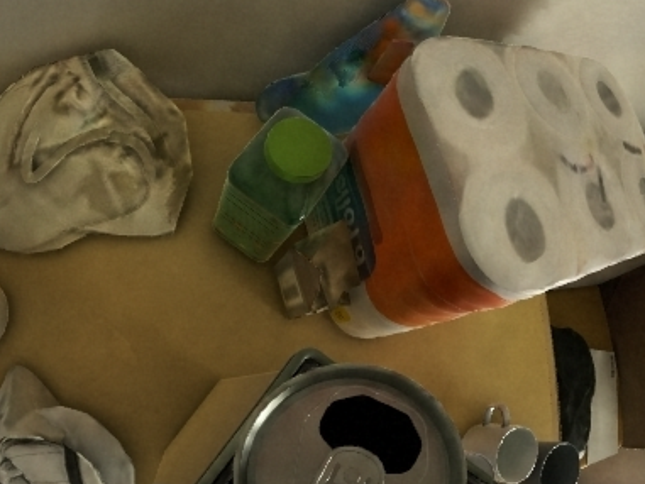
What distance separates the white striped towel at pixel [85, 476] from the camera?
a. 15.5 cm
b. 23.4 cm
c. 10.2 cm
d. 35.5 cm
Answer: d
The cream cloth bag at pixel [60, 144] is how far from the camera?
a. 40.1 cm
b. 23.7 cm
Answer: a
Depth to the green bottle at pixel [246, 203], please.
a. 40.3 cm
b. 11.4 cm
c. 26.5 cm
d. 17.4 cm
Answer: a
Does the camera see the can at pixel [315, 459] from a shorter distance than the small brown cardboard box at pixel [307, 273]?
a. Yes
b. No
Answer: a
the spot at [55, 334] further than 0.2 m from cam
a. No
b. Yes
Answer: b
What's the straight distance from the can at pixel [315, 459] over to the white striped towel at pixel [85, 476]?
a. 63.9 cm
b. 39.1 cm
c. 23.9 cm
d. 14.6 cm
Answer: b
